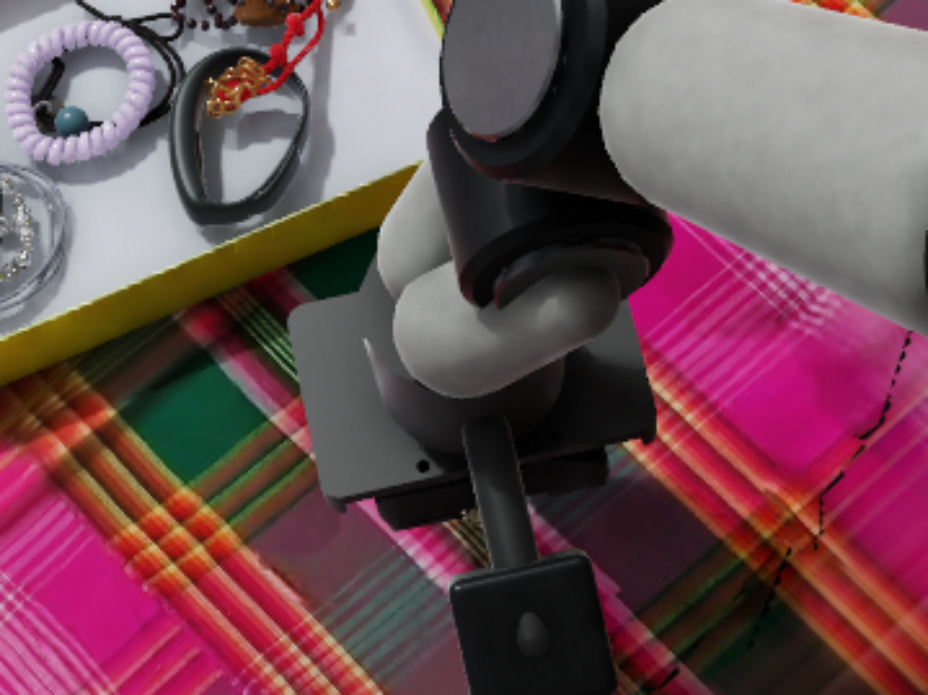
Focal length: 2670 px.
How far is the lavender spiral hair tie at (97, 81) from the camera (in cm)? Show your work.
Physical size ≈ 5.7 cm
Opposite edges: (8, 126), (152, 54)
Size in pixels = √((152 - 8)² + (126 - 54)²) = 161 px
Depth = focal length · physical size / size in pixels = 2670 · 5.7 / 161 = 94.5 cm
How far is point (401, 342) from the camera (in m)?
0.74
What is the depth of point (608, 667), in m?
0.76
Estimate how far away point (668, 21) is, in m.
0.61
